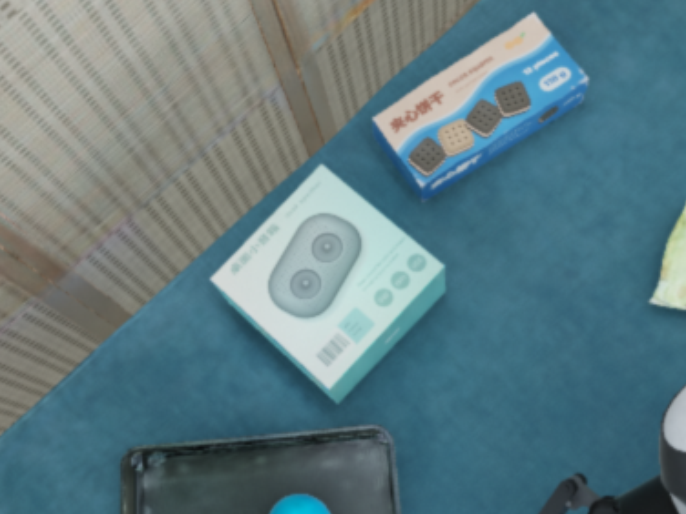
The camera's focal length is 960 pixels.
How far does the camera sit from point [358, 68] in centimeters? Approx. 168 centimetres
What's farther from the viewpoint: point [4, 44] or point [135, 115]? Point [135, 115]
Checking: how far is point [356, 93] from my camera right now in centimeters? Approx. 175 centimetres
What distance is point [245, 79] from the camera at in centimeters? Approx. 141 centimetres
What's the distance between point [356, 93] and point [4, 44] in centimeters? Approx. 86 centimetres
